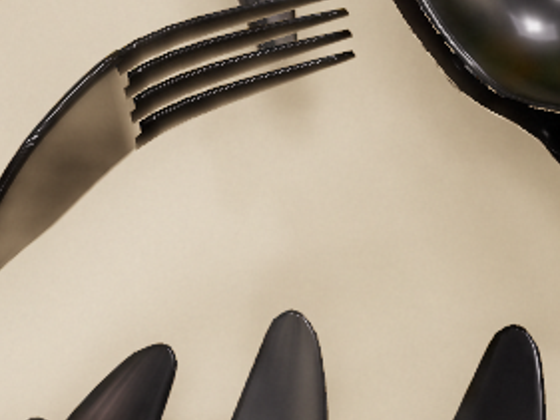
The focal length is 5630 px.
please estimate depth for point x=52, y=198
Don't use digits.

six hundred sixty-three millimetres

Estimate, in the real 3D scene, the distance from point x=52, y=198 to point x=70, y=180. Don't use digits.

three millimetres

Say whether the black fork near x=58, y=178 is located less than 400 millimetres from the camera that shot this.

no

